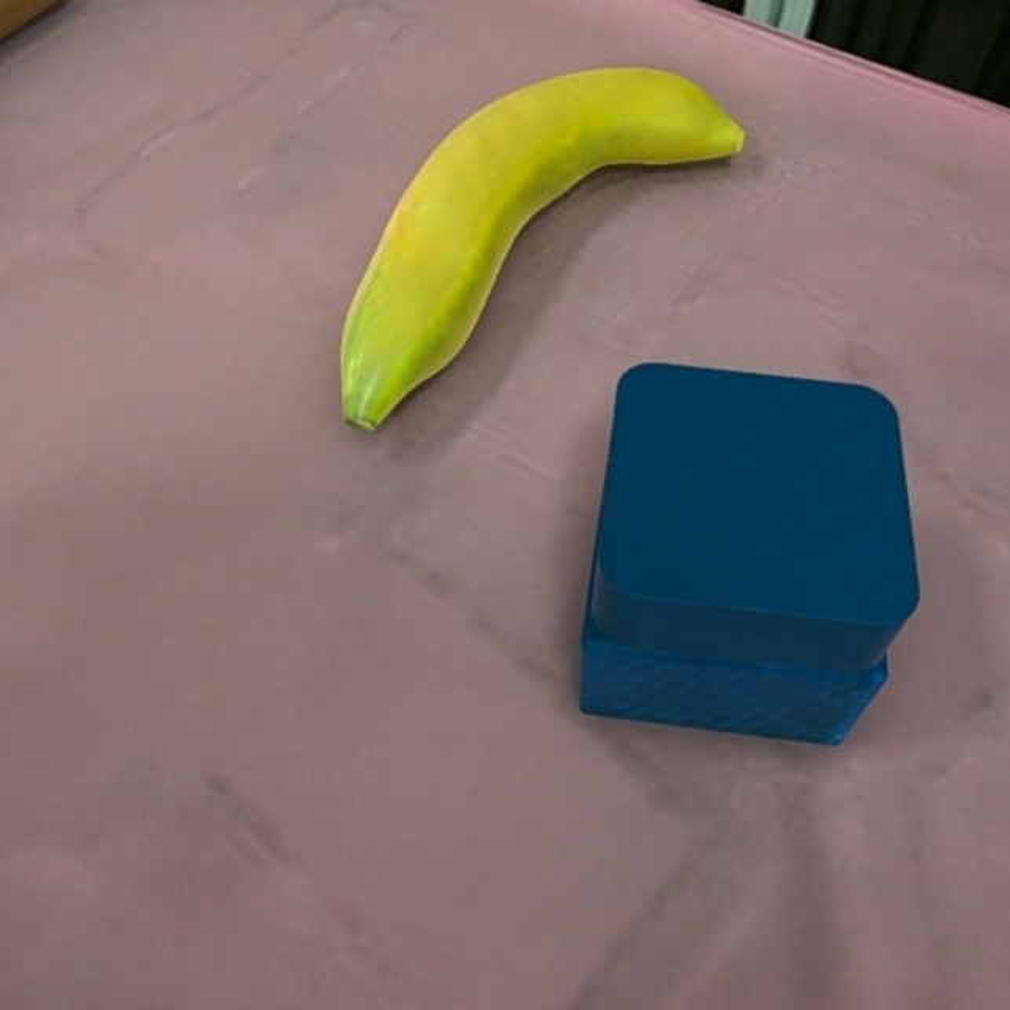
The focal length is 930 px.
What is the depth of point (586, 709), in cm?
22.6
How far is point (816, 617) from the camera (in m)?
0.180
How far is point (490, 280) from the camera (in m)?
0.294
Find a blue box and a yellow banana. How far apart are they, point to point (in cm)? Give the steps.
Blue box: pixel (756, 583), depth ≈ 18.3 cm
Yellow banana: pixel (404, 291), depth ≈ 26.4 cm
Offset in the image plane ≈ 11.3 cm
Depth offset = 26.4 − 18.3 = 8.1 cm
Distance = √(offset in the image plane² + depth offset²) = √(11.3² + 8.1²) = 13.9 cm
